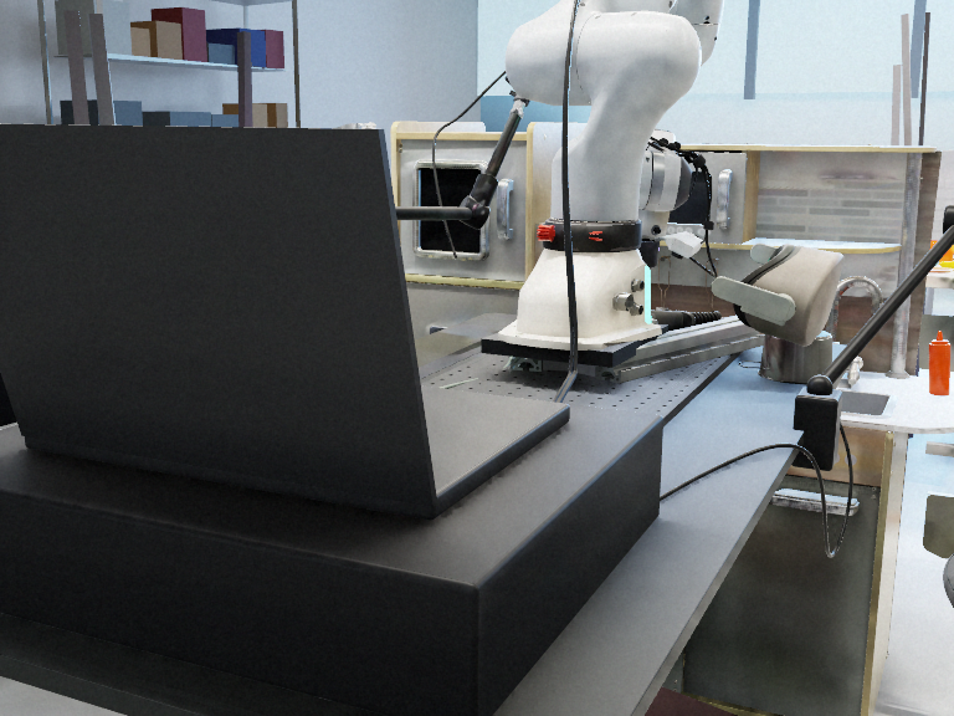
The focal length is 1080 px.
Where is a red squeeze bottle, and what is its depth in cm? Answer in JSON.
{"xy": [940, 373], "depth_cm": 186.0}
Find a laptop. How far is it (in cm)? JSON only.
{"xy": [229, 256], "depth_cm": 61.8}
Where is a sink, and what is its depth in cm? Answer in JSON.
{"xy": [882, 403], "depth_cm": 187.4}
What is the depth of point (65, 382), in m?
0.728
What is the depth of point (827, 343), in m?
1.361
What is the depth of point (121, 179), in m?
0.625
